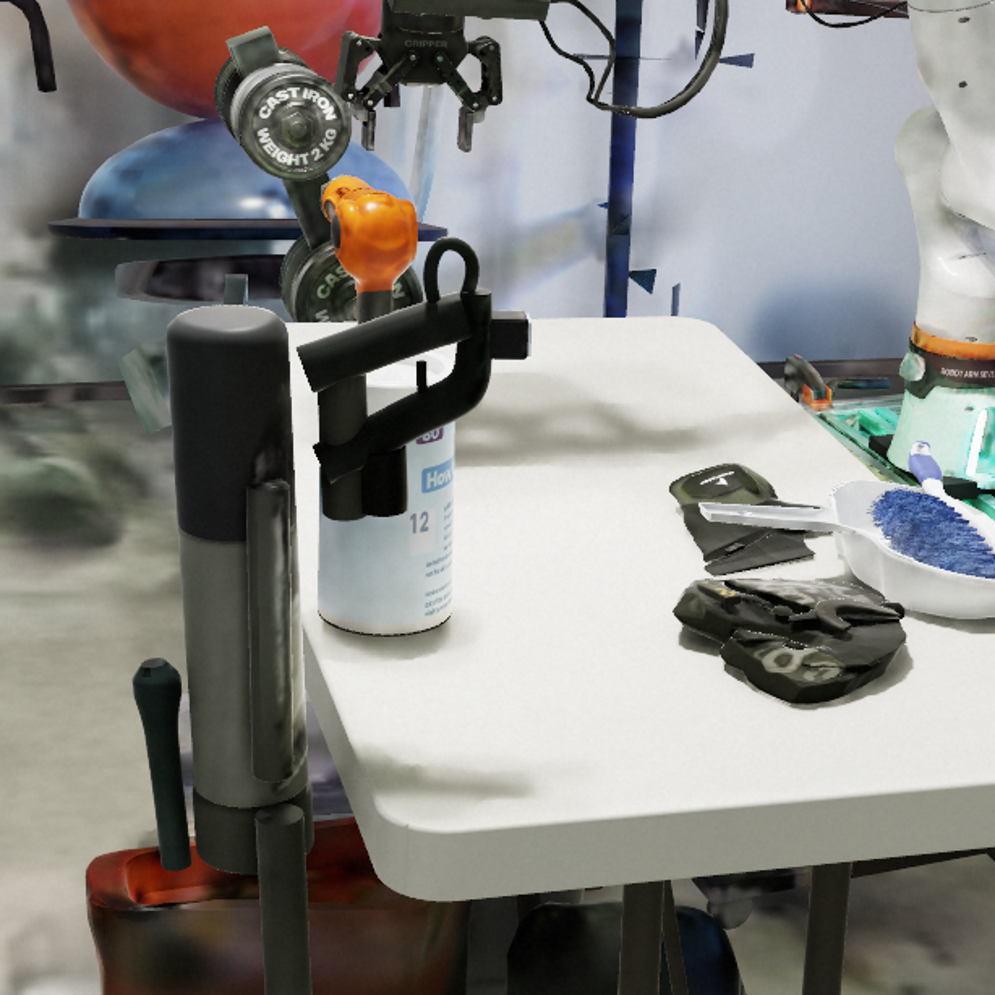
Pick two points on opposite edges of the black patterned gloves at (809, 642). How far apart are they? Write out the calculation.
Real span ≈ 16.4 cm
Edge pixels: (696, 632), (899, 650)
Span in the image = sqrt((899 - 696)^2 + (650 - 632)^2) = 204 px
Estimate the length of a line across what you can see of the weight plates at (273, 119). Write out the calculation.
Real span ≈ 12.4 cm
Edge pixels: (243, 150), (317, 76)
Span in the image = sqrt((317 - 243)^2 + (150 - 76)^2) = 105 px
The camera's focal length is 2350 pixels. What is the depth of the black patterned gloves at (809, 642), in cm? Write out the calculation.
Distance = focal length * real span / span in the image = 2350 * 16.4 / 204 = 188.9 cm
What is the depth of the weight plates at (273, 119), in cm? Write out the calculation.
Distance = focal length * real span / span in the image = 2350 * 12.4 / 105 = 277.5 cm
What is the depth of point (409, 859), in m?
1.600
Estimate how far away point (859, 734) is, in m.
1.778
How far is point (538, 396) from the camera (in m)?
2.480
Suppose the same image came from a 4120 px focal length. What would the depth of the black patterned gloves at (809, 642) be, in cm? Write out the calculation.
Distance = focal length * real span / span in the image = 4120 * 16.4 / 204 = 331.2 cm
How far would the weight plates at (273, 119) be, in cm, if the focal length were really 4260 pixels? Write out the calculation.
Distance = focal length * real span / span in the image = 4260 * 12.4 / 105 = 503.1 cm
